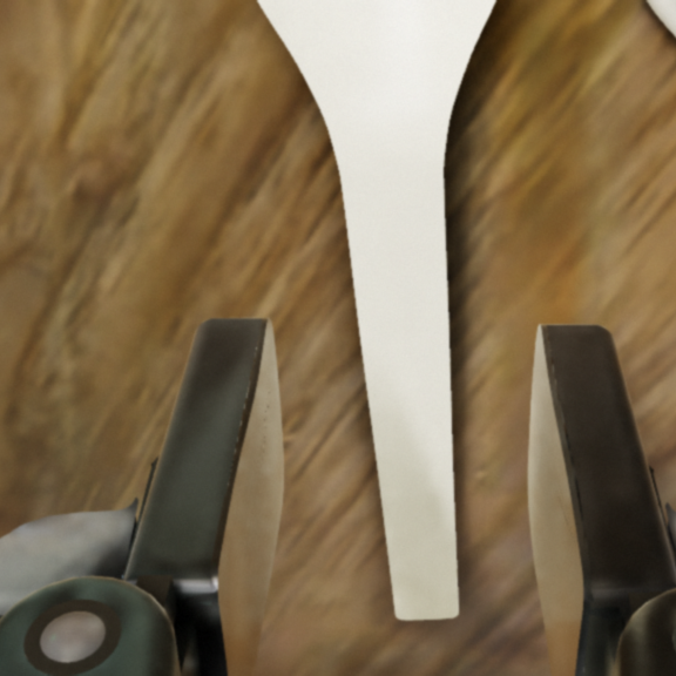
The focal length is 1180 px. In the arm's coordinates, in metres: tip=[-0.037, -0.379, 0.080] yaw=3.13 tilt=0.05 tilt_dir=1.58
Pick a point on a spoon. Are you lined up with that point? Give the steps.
Spoon: at (356, 60)
Spot straight below the gripper: (402, 239)
Error right in the picture ~ -0.005 m
Error up in the picture ~ 0.022 m
Picture right, in the arm's axes = (cos(yaw), sin(yaw)) = (cos(3.13), sin(3.13)) = (-1.000, 0.012)
Picture up, in the arm's axes = (-sin(yaw), cos(yaw)) = (-0.012, -1.000)
Move = error right * picture right + error up * picture up = -0.005 * (-1.000, 0.012) + 0.022 * (-0.012, -1.000) = (0.005, -0.022) m
Goal = tip + move = (-0.037, -0.379) + (0.005, -0.022) = (-0.032, -0.401) m
Length of the move = sqrt(0.005**2 + (-0.022)**2) = 0.023 m
Lined up (within 0.02 m)? 0.023 >= 0.02, so no
